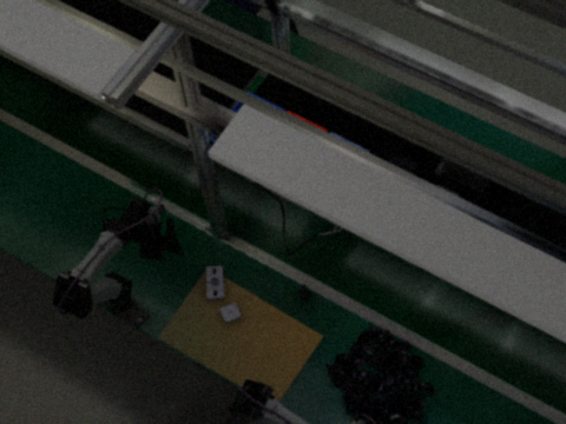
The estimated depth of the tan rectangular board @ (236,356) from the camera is 2.62 m.
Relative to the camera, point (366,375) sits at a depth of 2.55 m.
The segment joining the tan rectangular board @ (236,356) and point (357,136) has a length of 0.80 m.
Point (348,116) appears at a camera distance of 2.42 m.
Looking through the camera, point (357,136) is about 2.39 m away.
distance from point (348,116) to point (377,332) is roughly 0.71 m
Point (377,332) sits 2.65 m from the camera.
